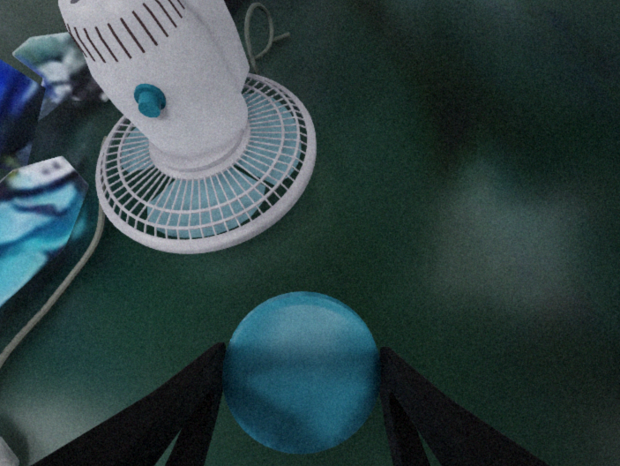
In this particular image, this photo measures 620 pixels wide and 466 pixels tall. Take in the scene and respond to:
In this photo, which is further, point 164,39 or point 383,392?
point 164,39

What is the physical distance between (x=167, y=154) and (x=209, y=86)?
3.07 inches

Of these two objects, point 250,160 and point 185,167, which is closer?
point 185,167

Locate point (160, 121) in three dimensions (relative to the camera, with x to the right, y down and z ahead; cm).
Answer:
(-11.2, -8.3, 20.4)

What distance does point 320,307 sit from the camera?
0.316 feet

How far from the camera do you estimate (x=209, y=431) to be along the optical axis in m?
0.085

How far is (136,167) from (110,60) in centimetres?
12.3

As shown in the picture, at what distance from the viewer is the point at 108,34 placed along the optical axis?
159 millimetres

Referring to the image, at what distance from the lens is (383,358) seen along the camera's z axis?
0.097 m

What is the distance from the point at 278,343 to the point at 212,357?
0.073 feet

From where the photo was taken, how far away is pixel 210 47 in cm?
19.8

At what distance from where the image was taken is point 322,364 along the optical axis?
96 mm

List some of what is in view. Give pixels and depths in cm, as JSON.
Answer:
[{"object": "cord", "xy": [253, 5], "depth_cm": 33.9}, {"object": "white desk fan", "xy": [167, 46], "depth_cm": 17.4}, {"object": "blue round cap", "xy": [288, 388], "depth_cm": 9.6}]

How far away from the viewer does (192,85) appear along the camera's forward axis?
193 mm

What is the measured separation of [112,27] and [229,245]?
0.157 meters

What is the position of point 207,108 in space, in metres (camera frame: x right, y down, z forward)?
(-0.079, -0.095, 0.211)

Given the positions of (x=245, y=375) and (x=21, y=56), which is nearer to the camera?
(x=245, y=375)

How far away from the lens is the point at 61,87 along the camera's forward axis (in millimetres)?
386
